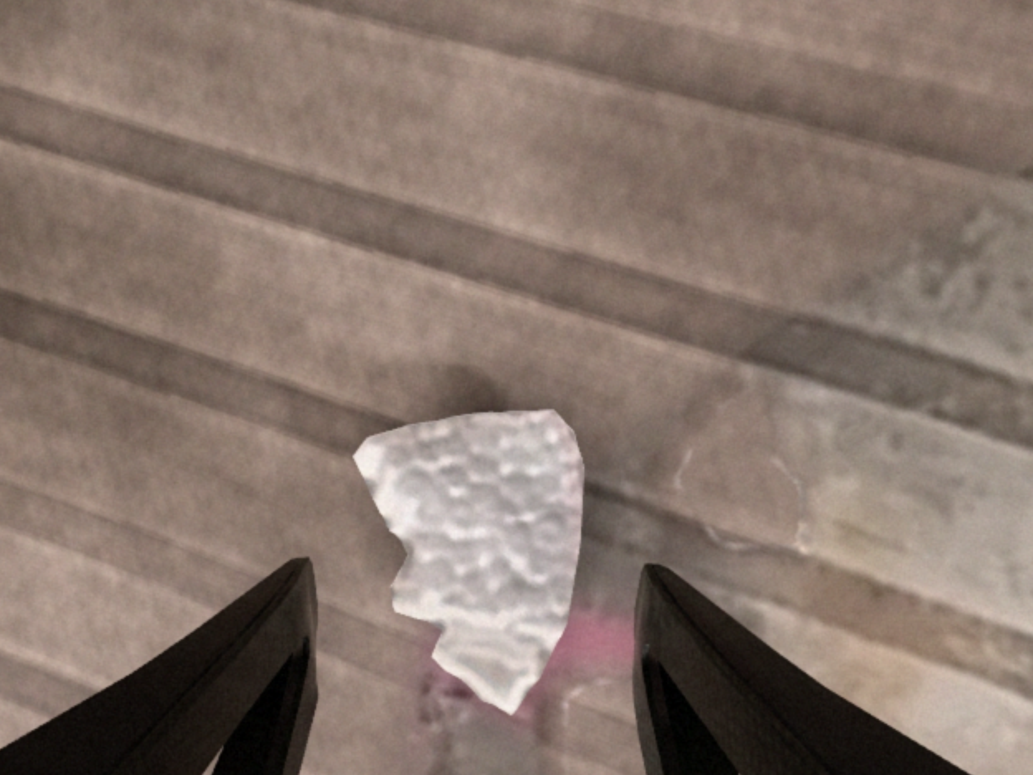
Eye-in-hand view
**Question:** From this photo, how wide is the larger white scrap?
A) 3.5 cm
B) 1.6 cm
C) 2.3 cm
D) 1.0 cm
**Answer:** A) 3.5 cm

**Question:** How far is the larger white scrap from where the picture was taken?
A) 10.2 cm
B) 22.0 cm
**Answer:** A) 10.2 cm

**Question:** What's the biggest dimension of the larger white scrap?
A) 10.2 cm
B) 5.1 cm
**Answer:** B) 5.1 cm

